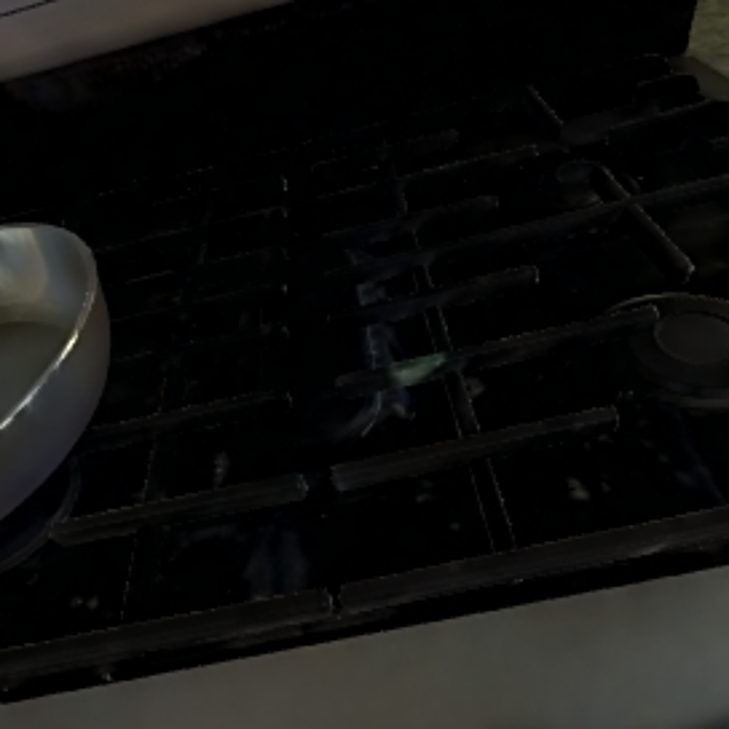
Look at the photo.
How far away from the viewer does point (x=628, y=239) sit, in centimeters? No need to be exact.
39 centimetres.
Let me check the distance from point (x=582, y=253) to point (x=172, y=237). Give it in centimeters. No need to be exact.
31 centimetres.
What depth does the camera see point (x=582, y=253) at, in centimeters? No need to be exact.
39 centimetres.
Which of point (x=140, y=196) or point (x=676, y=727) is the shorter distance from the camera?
Point (x=676, y=727).
